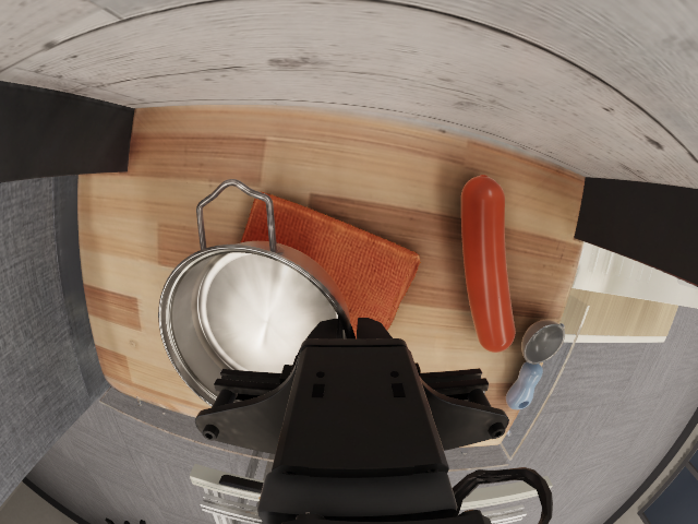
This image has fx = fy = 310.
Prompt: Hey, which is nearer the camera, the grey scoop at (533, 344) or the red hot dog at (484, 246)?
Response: red hot dog

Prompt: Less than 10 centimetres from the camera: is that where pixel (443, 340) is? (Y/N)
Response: N

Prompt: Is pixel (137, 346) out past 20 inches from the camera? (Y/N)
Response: N

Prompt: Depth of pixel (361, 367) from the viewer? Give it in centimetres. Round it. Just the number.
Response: 6

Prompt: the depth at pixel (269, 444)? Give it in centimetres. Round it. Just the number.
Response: 8

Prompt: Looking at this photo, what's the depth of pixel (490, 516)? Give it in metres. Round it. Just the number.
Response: 0.30

